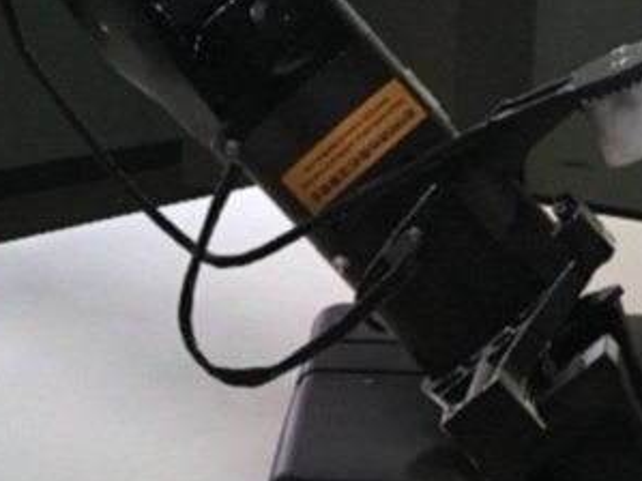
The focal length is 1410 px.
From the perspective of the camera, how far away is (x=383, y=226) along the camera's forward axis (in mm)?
406

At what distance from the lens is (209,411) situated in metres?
0.661

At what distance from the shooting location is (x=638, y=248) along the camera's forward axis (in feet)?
3.234

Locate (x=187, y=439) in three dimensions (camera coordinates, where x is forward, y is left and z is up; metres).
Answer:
(0.627, 0.058, -0.088)

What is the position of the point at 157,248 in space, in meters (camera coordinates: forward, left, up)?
(0.957, 0.108, -0.005)

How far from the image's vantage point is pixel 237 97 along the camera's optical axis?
0.408 meters

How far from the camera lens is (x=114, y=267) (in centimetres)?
90.6

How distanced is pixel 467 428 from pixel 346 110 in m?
0.102

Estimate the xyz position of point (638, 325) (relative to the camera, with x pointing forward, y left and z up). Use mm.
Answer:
(611, -140, -37)

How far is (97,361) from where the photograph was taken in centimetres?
72.8

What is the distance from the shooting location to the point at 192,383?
0.698 meters

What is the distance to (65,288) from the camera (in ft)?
2.811

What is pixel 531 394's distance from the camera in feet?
1.290
